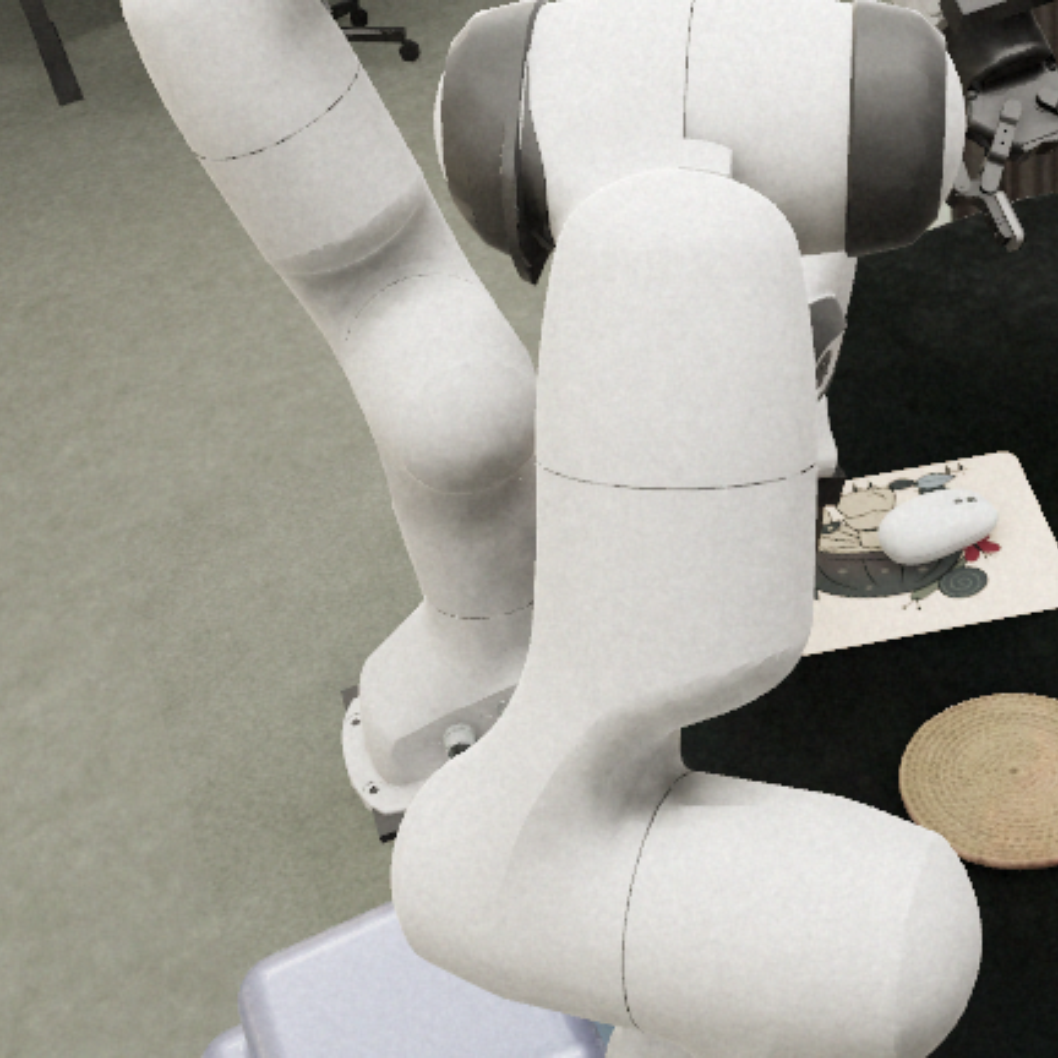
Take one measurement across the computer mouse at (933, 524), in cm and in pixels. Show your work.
True size ≈ 10.0 cm
Endpoints: (883, 550), (985, 499)
Size in pixels = √((985 - 883)² + (550 - 499)²) = 114 px
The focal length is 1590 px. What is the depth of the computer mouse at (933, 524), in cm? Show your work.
Depth = focal length · true size / size in pixels = 1590 · 10.0 / 114 = 139.5 cm
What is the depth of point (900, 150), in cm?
61.7
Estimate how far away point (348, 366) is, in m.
1.026
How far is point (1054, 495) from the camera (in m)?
1.361
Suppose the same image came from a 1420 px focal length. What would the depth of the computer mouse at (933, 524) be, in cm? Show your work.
Depth = focal length · true size / size in pixels = 1420 · 10.0 / 114 = 124.6 cm
